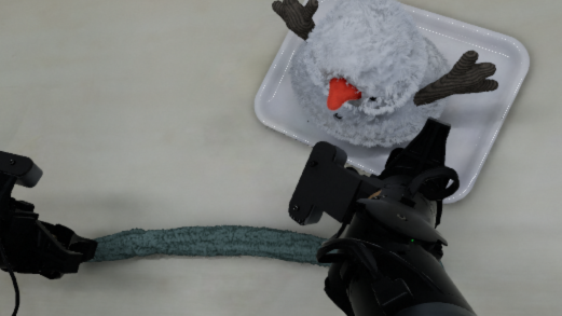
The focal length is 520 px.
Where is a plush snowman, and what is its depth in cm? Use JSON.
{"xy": [377, 92], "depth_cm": 44.6}
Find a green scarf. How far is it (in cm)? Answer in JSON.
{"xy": [119, 247], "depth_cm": 64.8}
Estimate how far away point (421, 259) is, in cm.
28.6
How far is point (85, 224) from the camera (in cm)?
70.9
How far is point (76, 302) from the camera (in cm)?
68.6
